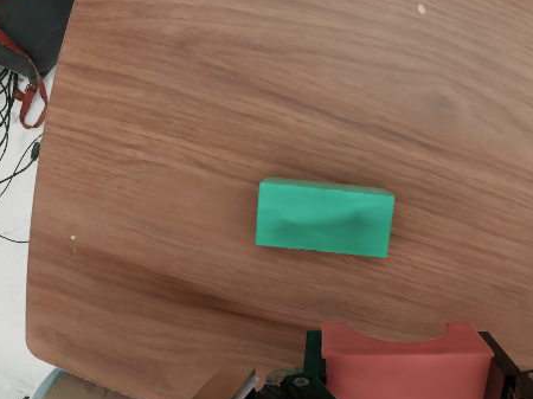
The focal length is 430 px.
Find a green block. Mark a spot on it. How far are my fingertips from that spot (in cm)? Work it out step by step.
Where the fingertips would meet: pixel (395, 349), depth ≈ 16.7 cm
Green block: pixel (348, 226), depth ≈ 19.0 cm
Ahead = object depth - fingertip depth = 19.0 - 16.7 = 2.3 cm
Right of the fingertips ≈ -1.7 cm
Down from the fingertips ≈ -5.0 cm
Straight-line distance = √(ahead² + right² + down²) = √(2.3² + (-1.7)² + (-5.0)²) = 5.8 cm
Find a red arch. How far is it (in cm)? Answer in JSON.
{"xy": [358, 368], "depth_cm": 13.8}
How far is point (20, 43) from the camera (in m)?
0.784
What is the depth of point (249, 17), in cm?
19.5
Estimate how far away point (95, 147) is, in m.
0.216
